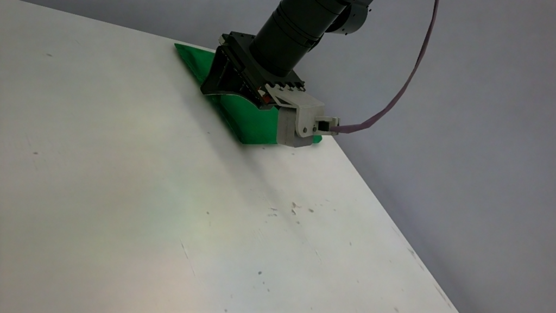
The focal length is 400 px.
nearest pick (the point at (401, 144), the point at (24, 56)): point at (24, 56)
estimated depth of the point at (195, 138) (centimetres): 47.1
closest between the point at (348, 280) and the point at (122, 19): point at (348, 280)
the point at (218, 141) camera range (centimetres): 49.7
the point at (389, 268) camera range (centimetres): 56.6
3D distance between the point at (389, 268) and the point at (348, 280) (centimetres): 10.6
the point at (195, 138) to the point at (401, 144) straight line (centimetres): 38.3
